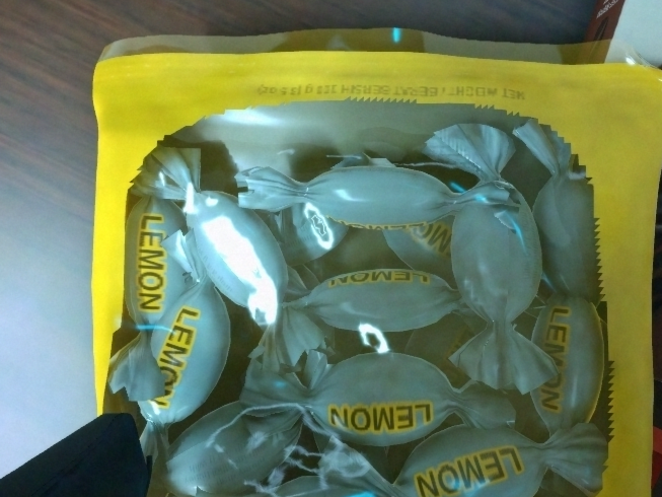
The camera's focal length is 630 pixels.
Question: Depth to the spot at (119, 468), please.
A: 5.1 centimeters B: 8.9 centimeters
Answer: B

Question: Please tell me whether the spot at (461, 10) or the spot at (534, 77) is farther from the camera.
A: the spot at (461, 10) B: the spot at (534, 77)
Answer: A

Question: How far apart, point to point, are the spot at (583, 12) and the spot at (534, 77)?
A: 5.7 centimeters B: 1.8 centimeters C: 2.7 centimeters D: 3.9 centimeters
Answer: D

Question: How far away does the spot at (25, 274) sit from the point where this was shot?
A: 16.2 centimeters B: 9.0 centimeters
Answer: A

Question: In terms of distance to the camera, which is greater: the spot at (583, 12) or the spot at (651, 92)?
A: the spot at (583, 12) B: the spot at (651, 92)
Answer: A

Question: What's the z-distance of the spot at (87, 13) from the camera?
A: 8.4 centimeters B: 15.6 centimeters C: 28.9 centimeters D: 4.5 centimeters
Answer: B

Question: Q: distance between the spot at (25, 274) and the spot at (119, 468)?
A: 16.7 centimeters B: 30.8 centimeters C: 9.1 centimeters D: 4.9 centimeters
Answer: C

